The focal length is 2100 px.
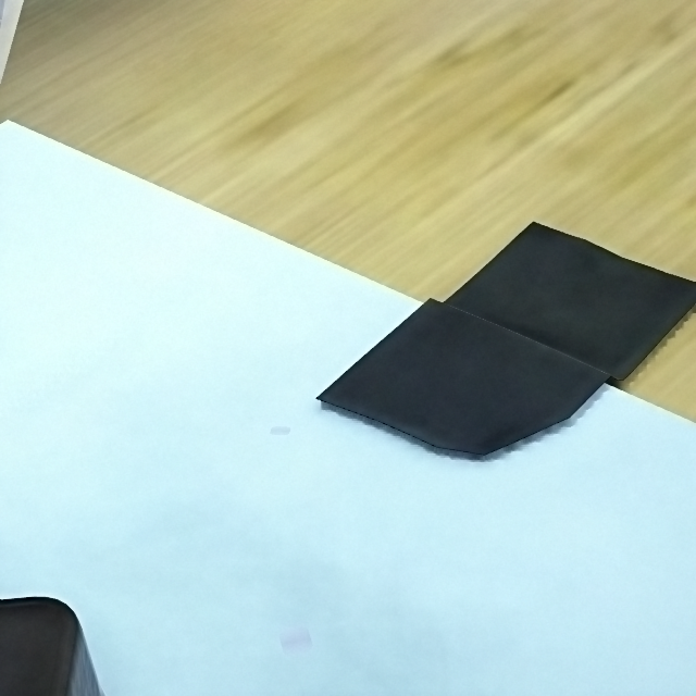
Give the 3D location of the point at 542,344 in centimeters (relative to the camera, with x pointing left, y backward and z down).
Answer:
(-4.1, -44.6, -0.1)

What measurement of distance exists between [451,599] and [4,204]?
0.181 m

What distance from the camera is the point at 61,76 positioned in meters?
0.566

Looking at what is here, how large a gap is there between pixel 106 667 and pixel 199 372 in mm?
86

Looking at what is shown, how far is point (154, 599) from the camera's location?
39.7 cm

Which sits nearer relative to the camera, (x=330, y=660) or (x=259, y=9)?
(x=330, y=660)

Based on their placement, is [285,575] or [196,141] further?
[196,141]

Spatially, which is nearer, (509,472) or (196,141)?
(509,472)

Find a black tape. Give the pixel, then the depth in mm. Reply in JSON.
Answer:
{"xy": [504, 331], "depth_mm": 446}

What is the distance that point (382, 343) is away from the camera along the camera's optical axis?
44.8cm

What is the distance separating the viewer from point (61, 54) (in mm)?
576

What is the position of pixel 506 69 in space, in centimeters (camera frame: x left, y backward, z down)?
(-4.1, -54.2, -7.2)

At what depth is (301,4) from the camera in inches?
22.93

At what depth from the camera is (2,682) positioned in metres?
0.309

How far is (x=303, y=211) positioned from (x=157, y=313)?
5.2 centimetres

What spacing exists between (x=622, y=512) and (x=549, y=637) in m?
0.035

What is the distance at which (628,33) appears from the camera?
0.549m

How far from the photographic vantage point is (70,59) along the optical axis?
573mm
